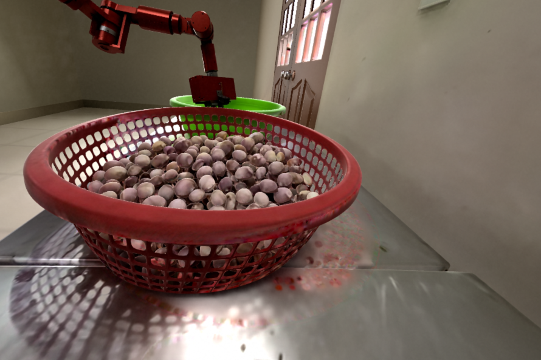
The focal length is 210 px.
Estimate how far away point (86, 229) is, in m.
0.177
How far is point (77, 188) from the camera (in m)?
0.149
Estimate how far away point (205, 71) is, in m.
0.678
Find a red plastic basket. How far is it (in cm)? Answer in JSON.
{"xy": [301, 216], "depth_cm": 14.8}
